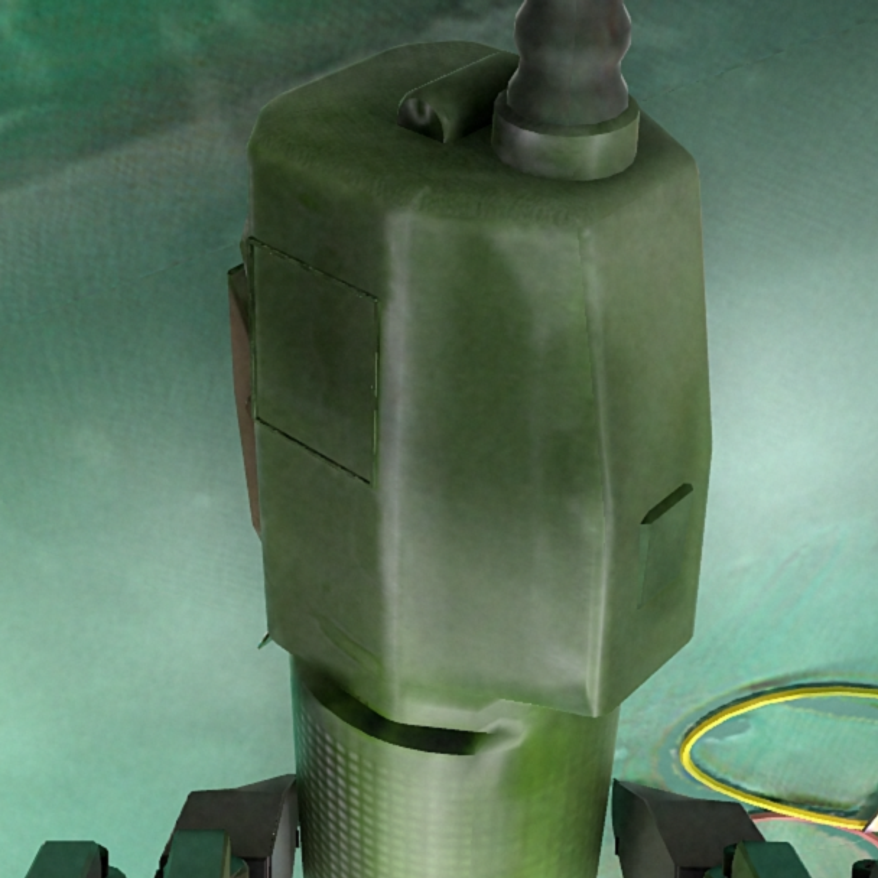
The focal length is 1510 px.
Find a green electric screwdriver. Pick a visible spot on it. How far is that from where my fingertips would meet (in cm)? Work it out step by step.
Where the fingertips would meet: at (451, 796), depth ~ 23.0 cm
Green electric screwdriver: at (448, 405), depth ~ 14.4 cm
Forward = object depth - fingertip depth = 14.4 - 23.0 = -8.6 cm
Right of the fingertips ~ -0.5 cm
Down from the fingertips ~ -5.6 cm
Total distance = sqrt(forward**2 + right**2 + down**2) = sqrt((-8.6)**2 + (-0.5)**2 + (-5.6)**2) = 10.3 cm
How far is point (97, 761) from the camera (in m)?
0.282
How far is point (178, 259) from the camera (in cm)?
22.0
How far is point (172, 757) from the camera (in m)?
0.281
